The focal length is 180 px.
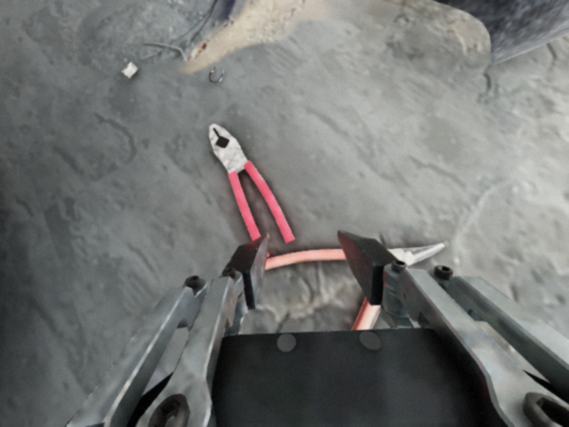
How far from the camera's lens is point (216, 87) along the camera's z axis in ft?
0.75

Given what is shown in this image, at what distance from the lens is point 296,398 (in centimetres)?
3.2

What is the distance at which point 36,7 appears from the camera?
10.50 inches

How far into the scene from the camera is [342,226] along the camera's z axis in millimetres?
196

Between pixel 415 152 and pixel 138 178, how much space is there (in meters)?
0.34

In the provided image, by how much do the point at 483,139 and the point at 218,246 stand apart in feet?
1.07

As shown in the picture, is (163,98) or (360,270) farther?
(163,98)

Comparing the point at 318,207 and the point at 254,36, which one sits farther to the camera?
the point at 254,36

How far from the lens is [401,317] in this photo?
66 mm

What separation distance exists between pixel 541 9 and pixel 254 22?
0.925 ft

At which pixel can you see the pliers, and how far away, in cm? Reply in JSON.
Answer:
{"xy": [224, 140], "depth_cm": 20.5}

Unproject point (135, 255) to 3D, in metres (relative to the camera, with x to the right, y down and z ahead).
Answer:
(-0.175, 0.050, 0.206)

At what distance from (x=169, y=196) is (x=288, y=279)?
0.569 feet

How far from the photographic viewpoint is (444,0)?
0.459 ft

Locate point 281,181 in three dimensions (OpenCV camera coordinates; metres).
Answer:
(-0.004, -0.038, 0.207)

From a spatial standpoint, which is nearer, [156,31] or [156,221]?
[156,221]

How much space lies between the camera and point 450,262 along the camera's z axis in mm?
184

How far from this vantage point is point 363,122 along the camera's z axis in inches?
8.28
